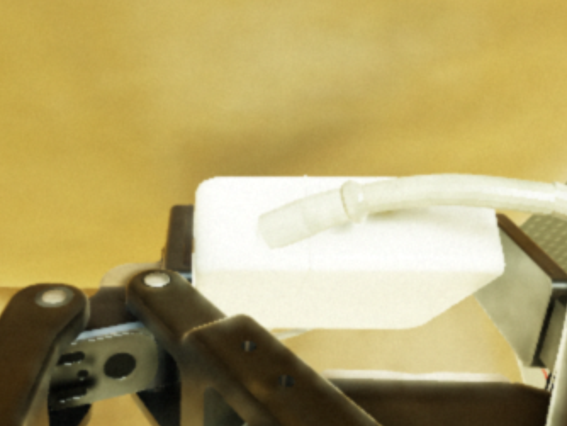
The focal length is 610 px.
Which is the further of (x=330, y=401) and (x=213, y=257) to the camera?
(x=213, y=257)

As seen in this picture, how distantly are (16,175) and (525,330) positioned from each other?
133 millimetres

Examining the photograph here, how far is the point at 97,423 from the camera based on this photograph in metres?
0.310

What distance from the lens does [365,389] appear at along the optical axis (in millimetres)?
96

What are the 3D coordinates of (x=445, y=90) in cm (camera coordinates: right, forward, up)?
(3.9, 15.5, 3.0)

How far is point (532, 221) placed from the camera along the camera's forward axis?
130.6cm

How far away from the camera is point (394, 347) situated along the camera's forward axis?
1.112 feet

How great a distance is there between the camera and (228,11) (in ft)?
0.383

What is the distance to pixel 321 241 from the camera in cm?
14.3

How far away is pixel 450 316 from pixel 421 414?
26.8cm

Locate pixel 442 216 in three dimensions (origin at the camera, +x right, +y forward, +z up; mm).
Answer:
(37, 148, -1)

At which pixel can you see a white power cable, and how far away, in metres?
(562, 206), 0.127 metres

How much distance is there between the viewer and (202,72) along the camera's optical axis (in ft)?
0.432

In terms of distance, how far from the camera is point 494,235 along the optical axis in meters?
0.150

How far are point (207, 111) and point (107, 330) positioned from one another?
6.0 cm

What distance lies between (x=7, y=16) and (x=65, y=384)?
7.0cm
